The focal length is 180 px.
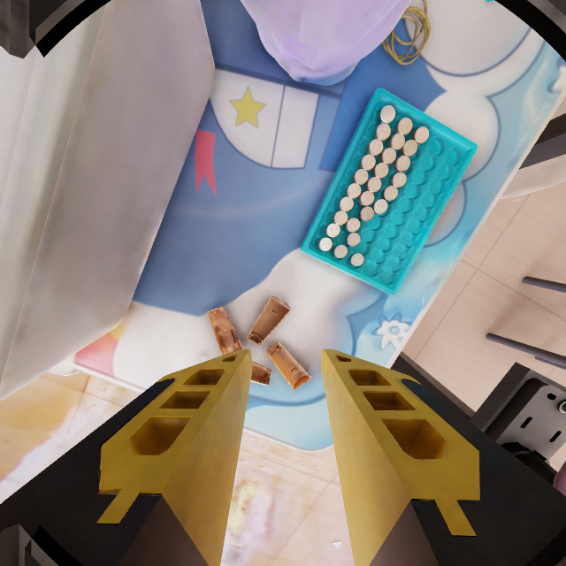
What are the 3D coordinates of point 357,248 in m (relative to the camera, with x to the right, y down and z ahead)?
(0.066, -0.031, 0.161)

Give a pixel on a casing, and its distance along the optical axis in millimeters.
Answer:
(276, 309), 173 millimeters

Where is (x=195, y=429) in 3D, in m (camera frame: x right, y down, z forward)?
(-0.021, 0.035, 0.043)

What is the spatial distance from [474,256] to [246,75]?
96.3cm

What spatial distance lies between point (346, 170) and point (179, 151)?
128mm

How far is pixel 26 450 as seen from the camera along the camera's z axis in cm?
82.1

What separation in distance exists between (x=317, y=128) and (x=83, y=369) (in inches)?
12.26

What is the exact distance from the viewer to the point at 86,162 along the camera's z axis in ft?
0.27

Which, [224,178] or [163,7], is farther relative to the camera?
[224,178]

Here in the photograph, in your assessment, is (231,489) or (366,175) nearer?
(231,489)

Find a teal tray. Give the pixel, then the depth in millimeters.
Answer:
(447, 157), 149 millimeters

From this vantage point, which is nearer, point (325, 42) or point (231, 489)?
point (231, 489)

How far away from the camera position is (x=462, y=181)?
15.8 centimetres

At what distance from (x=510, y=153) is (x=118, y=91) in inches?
10.86

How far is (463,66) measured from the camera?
14.2cm

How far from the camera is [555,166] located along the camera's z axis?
1.441 ft

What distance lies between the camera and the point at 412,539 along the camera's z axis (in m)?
0.03

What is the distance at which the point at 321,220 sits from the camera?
15.4cm

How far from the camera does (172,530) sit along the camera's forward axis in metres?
0.03
